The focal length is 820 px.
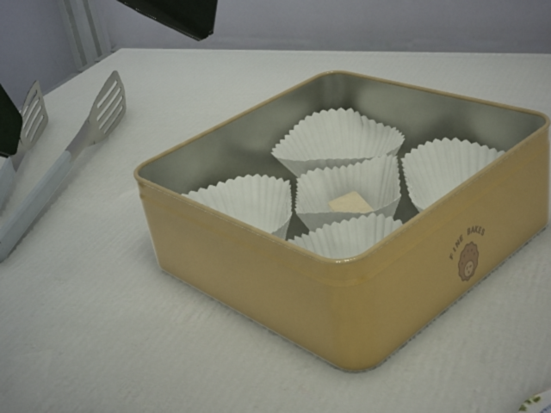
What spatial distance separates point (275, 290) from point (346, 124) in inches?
7.55

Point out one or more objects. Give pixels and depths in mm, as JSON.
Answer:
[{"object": "white paper cup", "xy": [337, 144], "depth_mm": 559}]

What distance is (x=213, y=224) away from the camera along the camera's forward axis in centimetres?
41.8

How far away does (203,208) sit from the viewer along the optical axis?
16.45 inches

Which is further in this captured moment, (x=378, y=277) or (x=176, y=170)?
(x=176, y=170)

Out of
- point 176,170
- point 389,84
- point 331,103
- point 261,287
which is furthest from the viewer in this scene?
point 331,103

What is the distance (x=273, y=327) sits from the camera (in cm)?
41.9

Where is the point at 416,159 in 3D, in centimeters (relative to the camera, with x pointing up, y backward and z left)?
(2.8, -48.6, -8.4)

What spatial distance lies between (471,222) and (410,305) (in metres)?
0.06

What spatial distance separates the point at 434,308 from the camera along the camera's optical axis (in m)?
0.41

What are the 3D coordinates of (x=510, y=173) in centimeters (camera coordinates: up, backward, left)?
(1.7, -42.3, -12.2)

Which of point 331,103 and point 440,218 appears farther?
point 331,103

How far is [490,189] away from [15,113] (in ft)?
0.86

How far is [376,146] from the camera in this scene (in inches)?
21.67

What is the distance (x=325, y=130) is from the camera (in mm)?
557

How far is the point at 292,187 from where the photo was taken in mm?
554

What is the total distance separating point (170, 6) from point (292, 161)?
35.9 cm

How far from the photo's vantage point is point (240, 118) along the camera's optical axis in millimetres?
517
